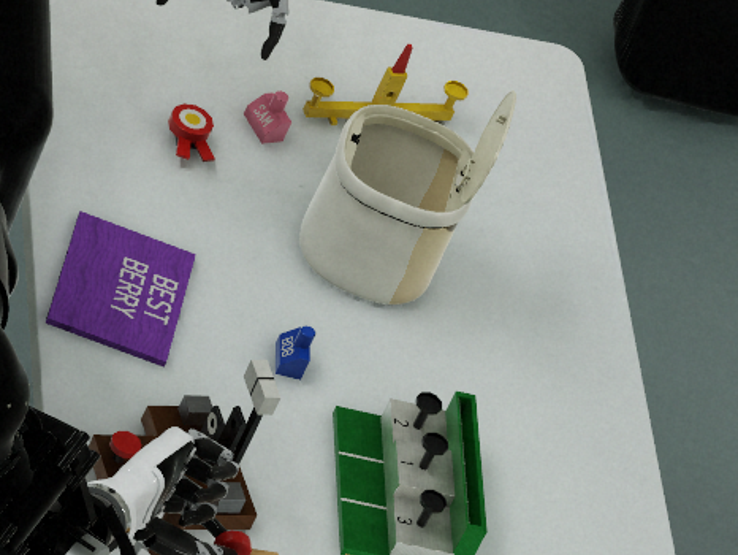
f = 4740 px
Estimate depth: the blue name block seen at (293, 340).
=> 423cm.
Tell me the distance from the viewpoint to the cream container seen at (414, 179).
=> 439cm.
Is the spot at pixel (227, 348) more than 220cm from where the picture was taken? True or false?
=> True.
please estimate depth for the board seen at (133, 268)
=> 425cm.
